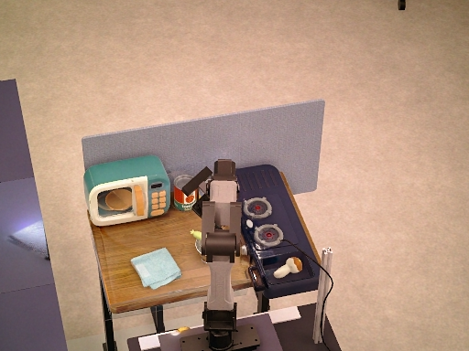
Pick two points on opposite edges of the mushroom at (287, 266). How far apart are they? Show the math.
Actual size ≈ 7.2 cm
Edges: (275, 270), (301, 262)
Apparent size = √((301 - 275)² + (270 - 262)²) = 27 px
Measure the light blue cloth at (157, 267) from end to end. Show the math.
Actual size ≈ 10.6 cm
Edges: (140, 276), (173, 259)
Apparent size = √((173 - 140)² + (276 - 259)²) = 37 px
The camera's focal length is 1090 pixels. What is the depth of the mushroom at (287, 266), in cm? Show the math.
Depth = focal length · actual size / apparent size = 1090 · 7.2 / 27 = 290.7 cm
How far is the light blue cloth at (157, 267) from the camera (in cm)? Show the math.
Depth = focal length · actual size / apparent size = 1090 · 10.6 / 37 = 312.3 cm
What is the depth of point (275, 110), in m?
3.123
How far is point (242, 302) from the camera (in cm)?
379.7
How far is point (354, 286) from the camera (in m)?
3.857
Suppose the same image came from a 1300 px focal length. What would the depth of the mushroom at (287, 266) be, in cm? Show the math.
Depth = focal length · actual size / apparent size = 1300 · 7.2 / 27 = 346.7 cm
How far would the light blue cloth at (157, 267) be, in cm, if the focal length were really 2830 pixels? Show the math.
Depth = focal length · actual size / apparent size = 2830 · 10.6 / 37 = 810.8 cm
